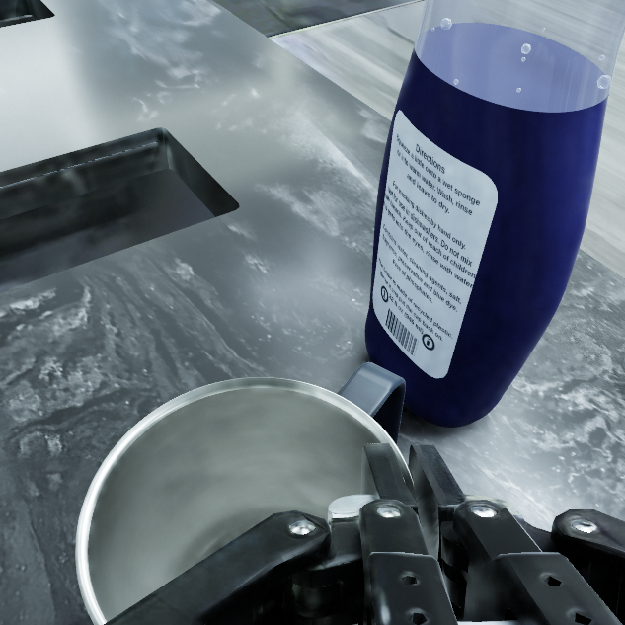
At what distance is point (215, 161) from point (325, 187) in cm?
9.7

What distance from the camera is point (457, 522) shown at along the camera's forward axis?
12.0cm

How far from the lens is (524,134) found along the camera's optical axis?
0.675 ft

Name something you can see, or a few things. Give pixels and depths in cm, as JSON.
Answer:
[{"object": "blue dish soap bottle", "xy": [494, 248], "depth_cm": 23.2}]

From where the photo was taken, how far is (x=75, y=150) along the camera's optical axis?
1.700 feet

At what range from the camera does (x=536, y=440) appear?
31.6 cm

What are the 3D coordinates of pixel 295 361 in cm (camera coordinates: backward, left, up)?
(-35.2, 1.0, -3.0)

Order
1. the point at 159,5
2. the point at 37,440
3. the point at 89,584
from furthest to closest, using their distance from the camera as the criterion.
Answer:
the point at 159,5
the point at 37,440
the point at 89,584

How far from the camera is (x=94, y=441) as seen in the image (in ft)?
1.01

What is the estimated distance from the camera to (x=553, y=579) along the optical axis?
9.3 centimetres

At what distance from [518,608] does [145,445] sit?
119mm

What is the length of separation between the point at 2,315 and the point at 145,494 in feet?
0.80

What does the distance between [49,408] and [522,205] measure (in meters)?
0.26

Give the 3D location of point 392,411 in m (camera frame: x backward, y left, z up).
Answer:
(-0.213, -0.029, -0.036)

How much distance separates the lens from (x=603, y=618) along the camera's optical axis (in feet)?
0.27

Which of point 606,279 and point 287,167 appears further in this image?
point 287,167

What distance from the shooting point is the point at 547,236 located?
0.728 feet

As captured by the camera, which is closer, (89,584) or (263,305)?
(89,584)
